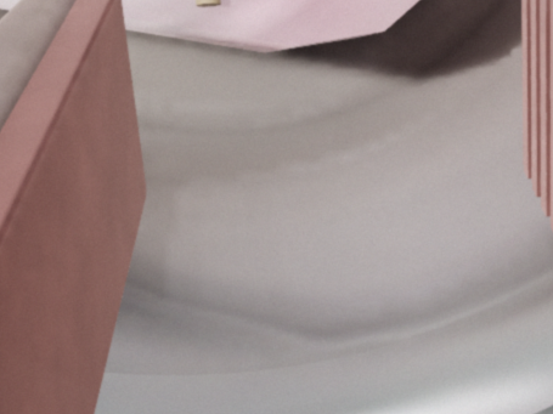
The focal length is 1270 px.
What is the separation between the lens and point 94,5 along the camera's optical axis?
3.97 inches

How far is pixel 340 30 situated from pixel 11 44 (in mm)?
143

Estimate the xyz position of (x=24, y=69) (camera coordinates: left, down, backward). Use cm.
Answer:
(1.7, -0.9, -8.5)

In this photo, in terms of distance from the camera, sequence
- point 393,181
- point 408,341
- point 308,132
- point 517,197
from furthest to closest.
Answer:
1. point 308,132
2. point 393,181
3. point 517,197
4. point 408,341

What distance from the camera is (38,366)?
0.220 ft

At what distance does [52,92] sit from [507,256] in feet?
0.42

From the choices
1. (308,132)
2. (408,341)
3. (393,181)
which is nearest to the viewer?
(408,341)

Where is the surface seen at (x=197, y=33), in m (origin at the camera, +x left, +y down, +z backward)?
(0.014, -0.031, -0.230)

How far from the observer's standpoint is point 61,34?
9.4cm

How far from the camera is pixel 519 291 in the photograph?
0.19 metres

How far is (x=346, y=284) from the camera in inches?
8.16

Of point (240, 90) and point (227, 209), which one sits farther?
point (240, 90)

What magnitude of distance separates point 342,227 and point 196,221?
0.03 meters

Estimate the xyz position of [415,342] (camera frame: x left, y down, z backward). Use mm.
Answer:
(-21, 20, -190)

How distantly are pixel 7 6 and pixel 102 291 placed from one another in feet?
0.51

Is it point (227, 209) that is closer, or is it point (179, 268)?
point (179, 268)

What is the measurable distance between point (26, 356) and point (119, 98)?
0.04m

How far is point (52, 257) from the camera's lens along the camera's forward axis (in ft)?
0.24

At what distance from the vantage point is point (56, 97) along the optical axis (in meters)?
0.08

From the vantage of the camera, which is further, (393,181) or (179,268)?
(393,181)

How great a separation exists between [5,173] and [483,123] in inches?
7.43

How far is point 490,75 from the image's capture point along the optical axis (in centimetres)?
26.5

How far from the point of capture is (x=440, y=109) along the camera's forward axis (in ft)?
0.87
